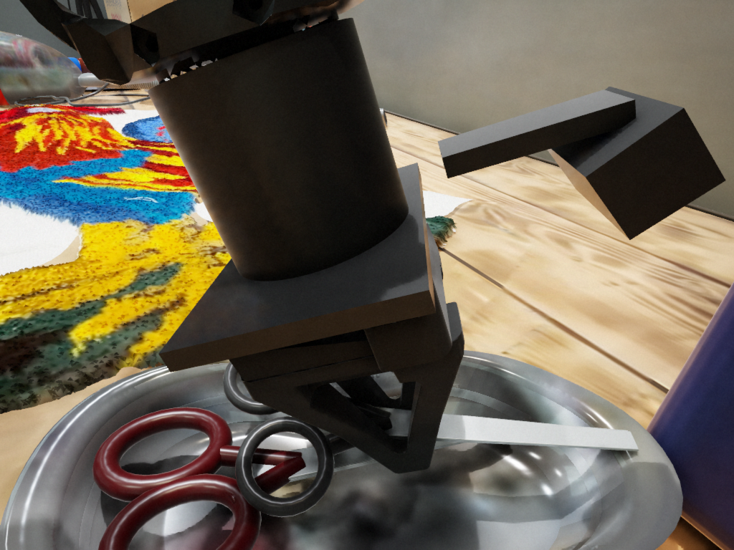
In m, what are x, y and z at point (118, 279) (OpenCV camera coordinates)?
(-0.186, 0.004, 0.340)

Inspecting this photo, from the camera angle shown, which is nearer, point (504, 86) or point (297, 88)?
point (297, 88)

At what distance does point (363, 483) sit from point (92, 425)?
11.3 centimetres

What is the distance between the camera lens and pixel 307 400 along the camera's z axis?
140 mm

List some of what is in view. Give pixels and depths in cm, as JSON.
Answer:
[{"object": "red-handled scissors", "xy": [142, 508], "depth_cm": 15.4}, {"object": "black-handled scissors", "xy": [314, 495], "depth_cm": 15.6}]

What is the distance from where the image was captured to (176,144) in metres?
0.115

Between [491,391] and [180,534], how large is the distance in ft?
0.478

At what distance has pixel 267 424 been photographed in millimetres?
178

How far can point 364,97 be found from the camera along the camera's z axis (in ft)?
0.376

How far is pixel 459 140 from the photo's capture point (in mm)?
131

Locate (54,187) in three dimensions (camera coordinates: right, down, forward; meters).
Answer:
(-0.342, -0.095, 0.496)

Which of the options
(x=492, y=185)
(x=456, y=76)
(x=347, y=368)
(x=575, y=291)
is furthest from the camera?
(x=456, y=76)

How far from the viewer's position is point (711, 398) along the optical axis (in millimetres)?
156

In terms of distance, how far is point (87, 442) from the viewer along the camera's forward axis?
0.175 m

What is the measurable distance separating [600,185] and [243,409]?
0.153 metres

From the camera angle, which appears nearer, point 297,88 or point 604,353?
point 297,88

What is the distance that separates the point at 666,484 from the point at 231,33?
0.195 meters

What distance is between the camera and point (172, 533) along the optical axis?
0.174 meters
